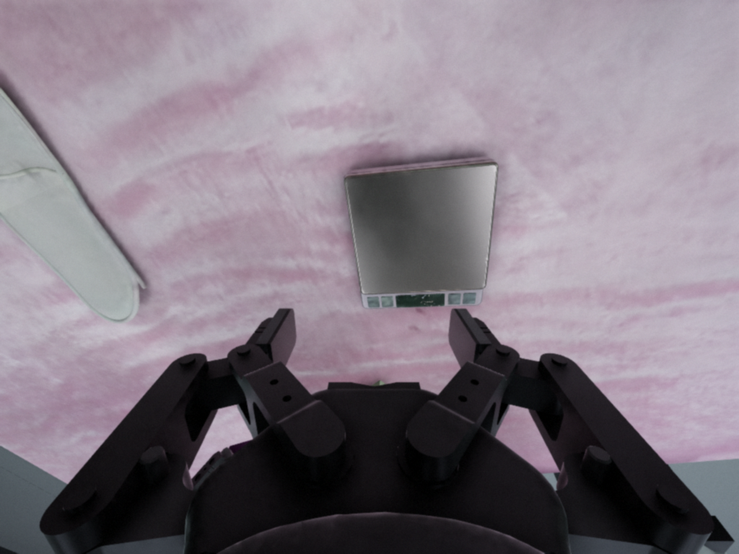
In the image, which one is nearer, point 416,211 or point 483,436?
point 483,436

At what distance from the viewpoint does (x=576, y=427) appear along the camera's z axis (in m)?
0.083

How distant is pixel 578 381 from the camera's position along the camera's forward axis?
9.5cm

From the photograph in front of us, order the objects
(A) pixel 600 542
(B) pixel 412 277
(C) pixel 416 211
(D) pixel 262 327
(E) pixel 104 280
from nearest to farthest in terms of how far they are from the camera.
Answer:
(A) pixel 600 542
(D) pixel 262 327
(C) pixel 416 211
(B) pixel 412 277
(E) pixel 104 280

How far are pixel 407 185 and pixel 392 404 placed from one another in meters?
0.141

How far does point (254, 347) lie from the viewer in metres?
0.114

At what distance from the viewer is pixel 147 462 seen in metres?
0.068

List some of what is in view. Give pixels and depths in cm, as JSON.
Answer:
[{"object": "kitchen scale", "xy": [412, 234], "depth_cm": 20.2}, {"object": "white slipper", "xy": [68, 238], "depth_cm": 24.6}]

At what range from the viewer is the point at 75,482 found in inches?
2.49

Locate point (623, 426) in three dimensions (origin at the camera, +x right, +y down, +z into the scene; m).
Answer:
(0.070, 0.041, 0.078)

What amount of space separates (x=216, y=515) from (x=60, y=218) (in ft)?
1.000

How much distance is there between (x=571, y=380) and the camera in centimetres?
9.5

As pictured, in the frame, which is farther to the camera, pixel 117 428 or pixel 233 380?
pixel 233 380

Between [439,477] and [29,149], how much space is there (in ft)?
1.082

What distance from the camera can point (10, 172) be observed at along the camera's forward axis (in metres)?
0.216

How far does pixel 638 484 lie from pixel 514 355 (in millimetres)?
48

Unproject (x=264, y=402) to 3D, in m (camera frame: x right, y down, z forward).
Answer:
(-0.029, 0.035, 0.079)

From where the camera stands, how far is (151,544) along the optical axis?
0.060 metres
